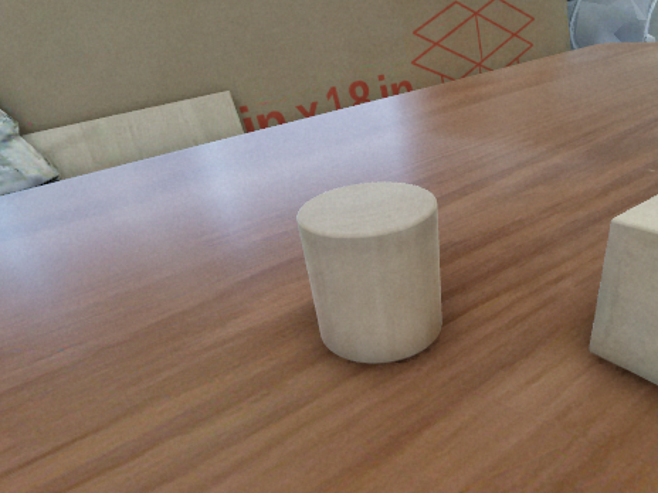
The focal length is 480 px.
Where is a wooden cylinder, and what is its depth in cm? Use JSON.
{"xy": [372, 234], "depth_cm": 8.6}
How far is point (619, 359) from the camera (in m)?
0.092
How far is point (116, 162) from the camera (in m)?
0.299
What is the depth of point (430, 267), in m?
0.096
